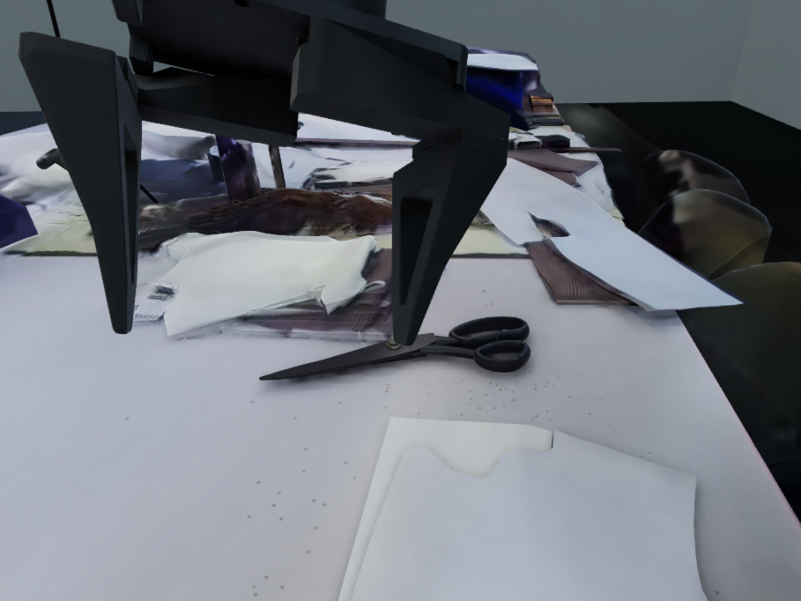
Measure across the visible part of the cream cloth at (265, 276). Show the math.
Real size: about 28.6 cm
Endpoints: (157, 291), (369, 263)
Apparent size = sqrt((369 - 157)^2 + (291 - 263)^2) = 214 px
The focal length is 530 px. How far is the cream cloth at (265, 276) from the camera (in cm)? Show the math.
Depth = focal length * real size / apparent size = 530 * 28.6 / 214 = 70.8 cm
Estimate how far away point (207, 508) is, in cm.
39.7
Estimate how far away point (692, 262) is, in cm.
179.8
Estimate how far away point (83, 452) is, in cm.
45.1
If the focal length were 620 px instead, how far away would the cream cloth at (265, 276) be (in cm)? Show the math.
Depth = focal length * real size / apparent size = 620 * 28.6 / 214 = 82.9 cm
